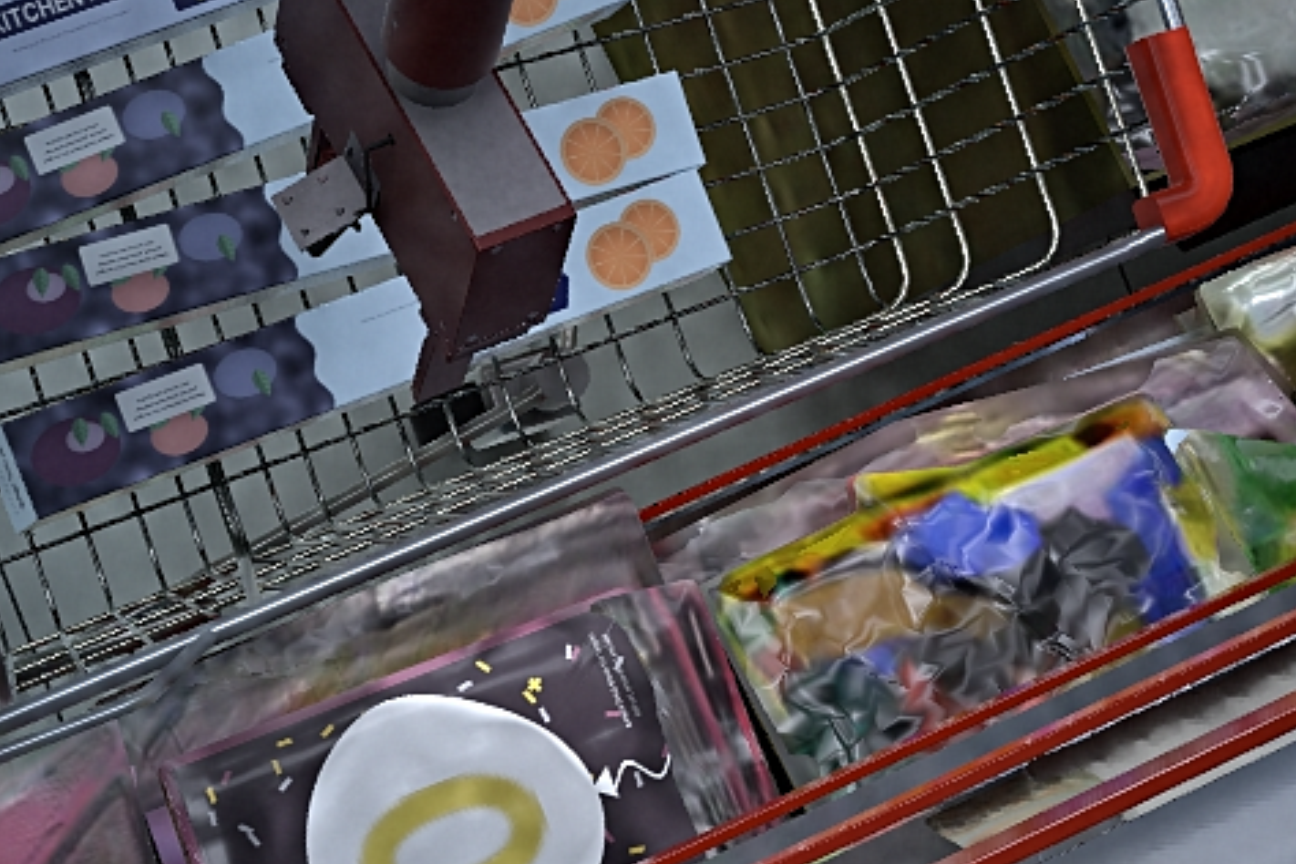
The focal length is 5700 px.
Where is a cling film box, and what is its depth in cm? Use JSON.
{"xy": [222, 408], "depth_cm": 237.4}
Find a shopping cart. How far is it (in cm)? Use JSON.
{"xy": [515, 384], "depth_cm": 278.1}
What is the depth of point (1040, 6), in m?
2.479
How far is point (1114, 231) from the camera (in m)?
2.930
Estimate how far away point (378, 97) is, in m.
2.212
